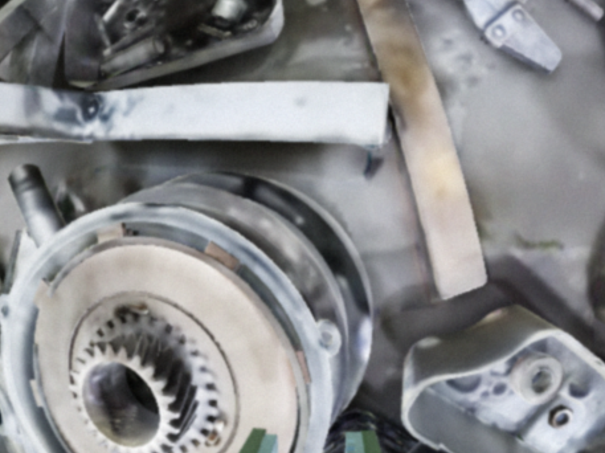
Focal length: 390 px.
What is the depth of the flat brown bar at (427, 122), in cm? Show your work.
Actual span: about 3.1 cm
Endpoints: (397, 131), (446, 117)
Span in the image = sqrt((446 - 397)^2 + (131 - 117)^2) = 51 px
Depth = focal length * actual span / span in the image = 390 * 3.1 / 51 = 23.7 cm
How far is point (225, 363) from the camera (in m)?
0.12
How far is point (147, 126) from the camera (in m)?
0.21
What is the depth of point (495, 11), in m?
0.22
